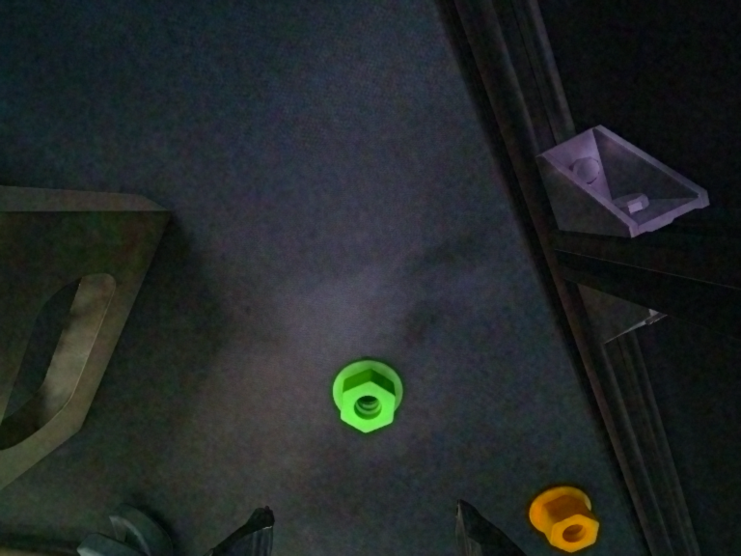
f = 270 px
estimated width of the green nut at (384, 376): 3 cm.
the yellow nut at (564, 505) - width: 3 cm.
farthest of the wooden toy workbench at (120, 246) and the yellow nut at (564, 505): The yellow nut.
